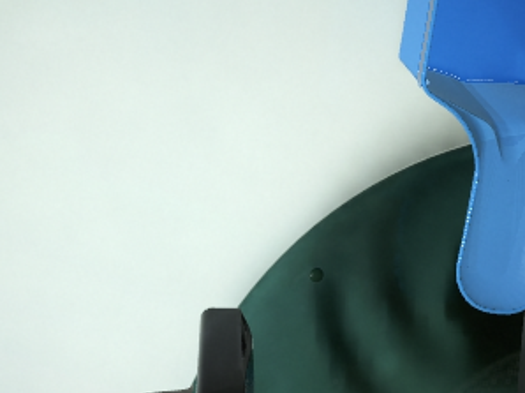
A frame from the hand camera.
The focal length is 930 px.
> hand lined up w/ the surface at (441,284) to within 0.02 meters? Format: JSON
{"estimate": false}
> Estimate the left/right move needed to align the gripper with the surface at (66,245). Use metres. Format: JSON Positive means left.
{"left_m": 0.070}
> How far must the end effector move forward until its tips are level with the surface at (441,284) (metres)? Format: JSON
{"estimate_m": 0.093}
> How much more forward travel do the fingers need to be level with the surface at (66,245) (metres)? Format: JSON
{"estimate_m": 0.091}
